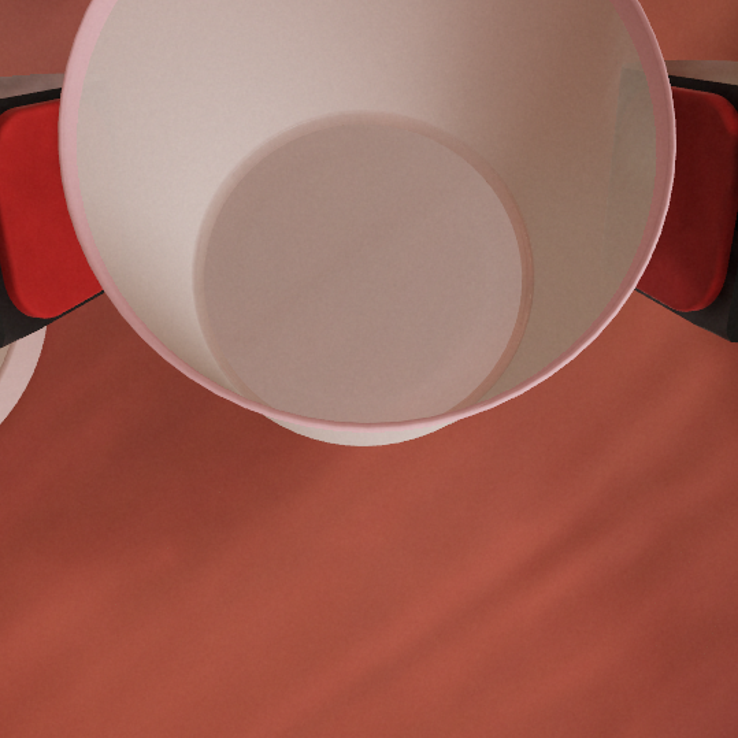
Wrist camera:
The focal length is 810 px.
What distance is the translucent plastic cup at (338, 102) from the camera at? It's 8.4 inches away.
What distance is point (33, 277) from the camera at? It's 5.1 inches away.
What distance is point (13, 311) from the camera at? It's 5.1 inches away.
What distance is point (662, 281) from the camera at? It's 5.4 inches away.
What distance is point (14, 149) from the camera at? It's 4.7 inches away.
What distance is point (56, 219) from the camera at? It's 5.2 inches away.
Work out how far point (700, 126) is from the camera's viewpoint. About 4.8 inches.
